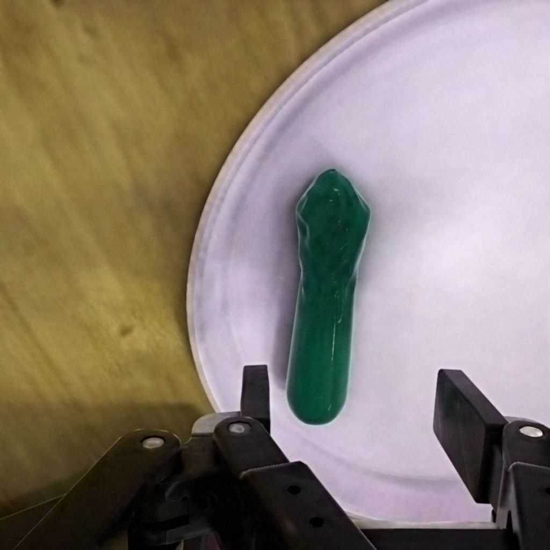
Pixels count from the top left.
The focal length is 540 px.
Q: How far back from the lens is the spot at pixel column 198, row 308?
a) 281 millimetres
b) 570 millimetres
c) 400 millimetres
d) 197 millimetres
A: d)
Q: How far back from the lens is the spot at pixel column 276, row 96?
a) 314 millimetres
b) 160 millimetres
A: b)
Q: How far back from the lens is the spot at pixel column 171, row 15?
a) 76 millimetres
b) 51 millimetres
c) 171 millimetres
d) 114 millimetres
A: c)
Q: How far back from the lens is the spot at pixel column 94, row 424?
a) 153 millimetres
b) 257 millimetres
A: b)
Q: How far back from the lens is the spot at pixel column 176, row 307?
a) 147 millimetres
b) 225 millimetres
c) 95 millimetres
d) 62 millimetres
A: b)
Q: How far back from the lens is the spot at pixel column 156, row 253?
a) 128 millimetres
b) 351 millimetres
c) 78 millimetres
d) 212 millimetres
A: d)
